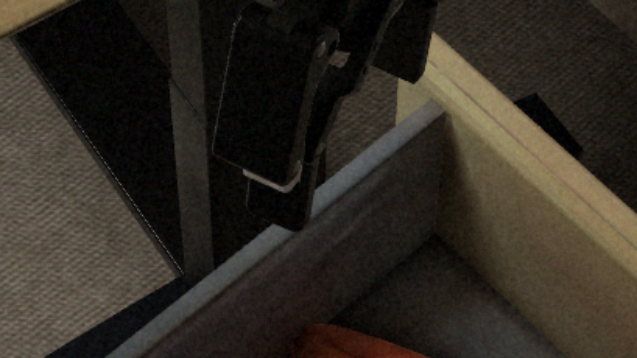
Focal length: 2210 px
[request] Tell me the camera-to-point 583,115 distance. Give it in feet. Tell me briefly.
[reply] It's roughly 7 ft from the lens.
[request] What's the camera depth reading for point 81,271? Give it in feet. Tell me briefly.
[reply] It's 6 ft away.
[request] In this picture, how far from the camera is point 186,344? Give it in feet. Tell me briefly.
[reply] Depth: 4 ft.
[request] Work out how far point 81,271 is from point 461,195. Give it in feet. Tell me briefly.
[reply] I'd say 2 ft.
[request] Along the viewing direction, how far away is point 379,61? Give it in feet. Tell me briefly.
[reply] The camera is 3 ft from point 379,61.
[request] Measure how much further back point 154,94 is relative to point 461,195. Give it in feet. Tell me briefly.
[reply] Point 154,94 is 2 ft farther back.
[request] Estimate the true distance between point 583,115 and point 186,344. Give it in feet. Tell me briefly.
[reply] I get 3 ft.
